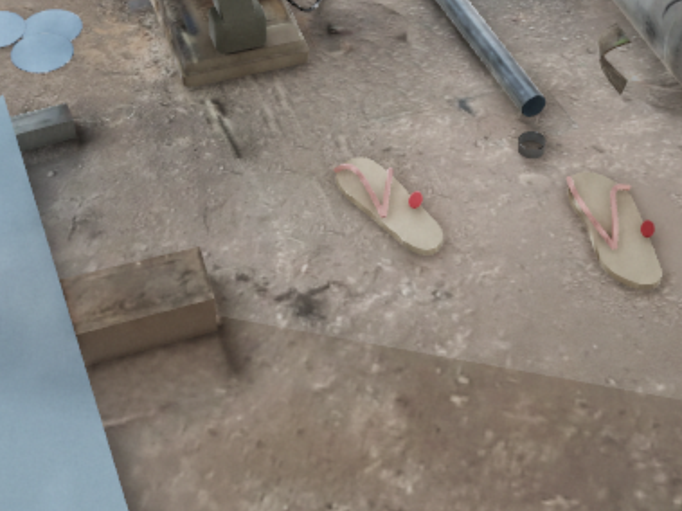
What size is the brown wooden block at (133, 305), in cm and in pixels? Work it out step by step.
Actual size ≈ 21.6 cm
Endpoints: (72, 323), (210, 285)
Apparent size = √((210 - 72)² + (323 - 285)²) = 143 px
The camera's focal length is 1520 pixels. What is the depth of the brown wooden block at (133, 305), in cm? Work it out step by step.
Depth = focal length × actual size / apparent size = 1520 × 21.6 / 143 = 229.6 cm
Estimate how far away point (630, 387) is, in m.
2.341
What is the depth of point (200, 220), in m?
2.587
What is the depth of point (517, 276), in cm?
251.0
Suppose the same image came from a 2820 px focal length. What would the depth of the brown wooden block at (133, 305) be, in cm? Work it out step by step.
Depth = focal length × actual size / apparent size = 2820 × 21.6 / 143 = 426.0 cm
